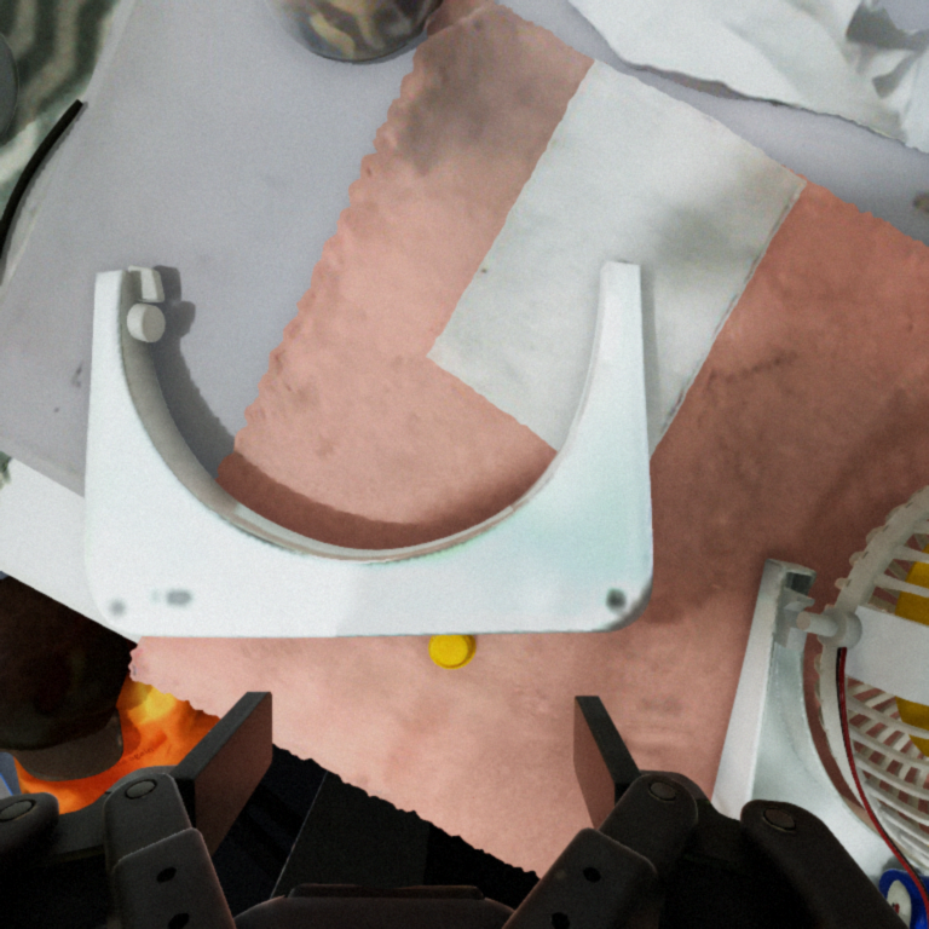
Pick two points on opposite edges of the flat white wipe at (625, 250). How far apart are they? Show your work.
True span ~ 13.5 cm
Endpoints: (527, 425), (704, 113)
Span in the image = sqrt((704 - 527)**2 + (425 - 113)**2) = 359 px
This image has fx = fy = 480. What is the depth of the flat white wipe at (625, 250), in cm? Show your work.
Distance from the camera = focal length * true span / span in the image = 480 * 13.5 / 359 = 18.1 cm
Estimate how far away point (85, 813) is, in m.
0.093
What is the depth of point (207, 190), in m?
0.189
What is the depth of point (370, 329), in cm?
18.8
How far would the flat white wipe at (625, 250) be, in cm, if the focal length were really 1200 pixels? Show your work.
Distance from the camera = focal length * true span / span in the image = 1200 * 13.5 / 359 = 45.1 cm
